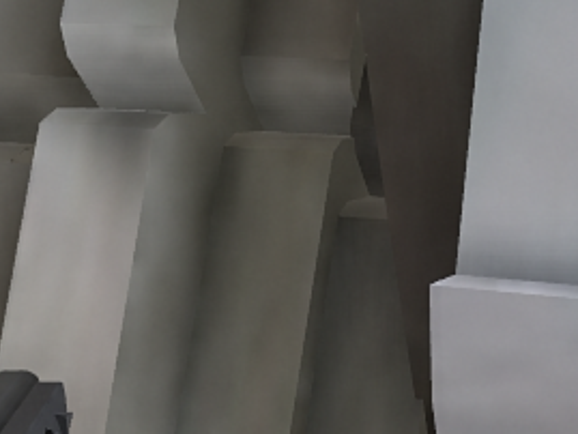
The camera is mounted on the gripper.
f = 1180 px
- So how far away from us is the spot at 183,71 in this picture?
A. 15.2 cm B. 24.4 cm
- A. 15.2 cm
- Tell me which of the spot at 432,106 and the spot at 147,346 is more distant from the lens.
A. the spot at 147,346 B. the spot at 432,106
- A. the spot at 147,346
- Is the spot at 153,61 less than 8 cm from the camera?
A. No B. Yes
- A. No
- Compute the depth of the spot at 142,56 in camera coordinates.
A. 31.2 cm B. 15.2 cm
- B. 15.2 cm
